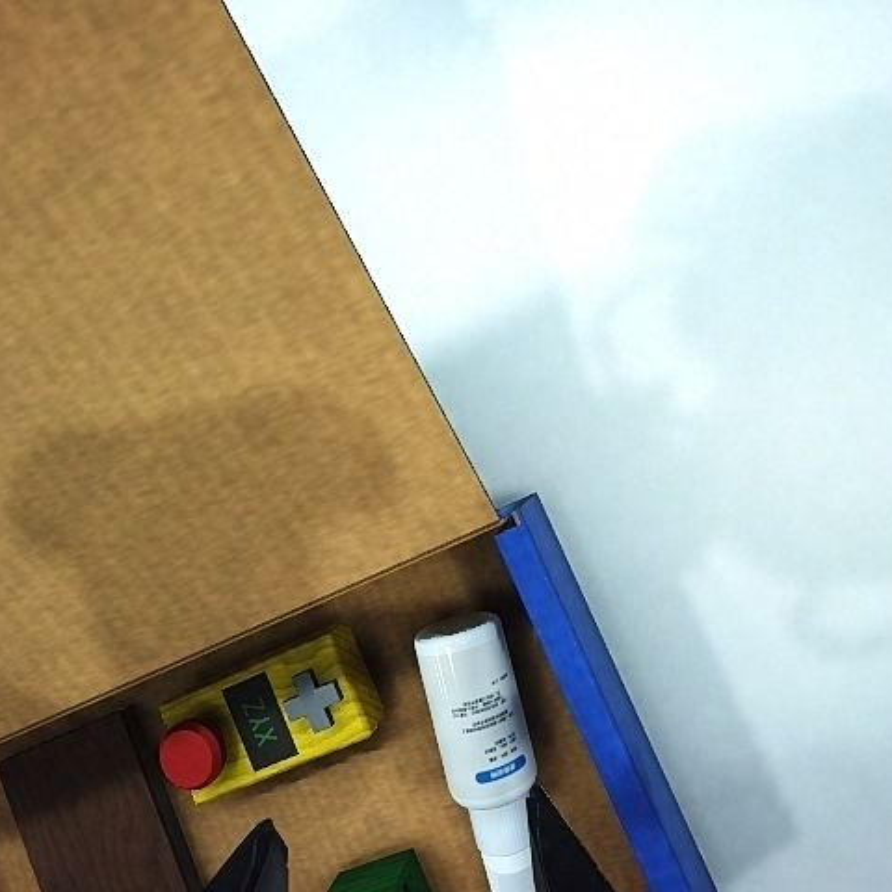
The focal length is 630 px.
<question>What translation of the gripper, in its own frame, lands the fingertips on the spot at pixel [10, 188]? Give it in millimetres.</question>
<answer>78 millimeters to the left; 99 millimeters up; 54 millimeters forward</answer>
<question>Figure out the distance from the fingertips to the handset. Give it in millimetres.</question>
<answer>~127 millimeters</answer>
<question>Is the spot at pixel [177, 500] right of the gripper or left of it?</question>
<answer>left</answer>
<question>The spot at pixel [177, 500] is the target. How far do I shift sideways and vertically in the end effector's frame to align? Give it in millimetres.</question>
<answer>58 millimeters to the left; 32 millimeters up</answer>
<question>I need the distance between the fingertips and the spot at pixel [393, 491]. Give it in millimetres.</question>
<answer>~70 millimeters</answer>
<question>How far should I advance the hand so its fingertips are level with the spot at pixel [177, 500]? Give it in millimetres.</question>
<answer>~62 millimeters</answer>
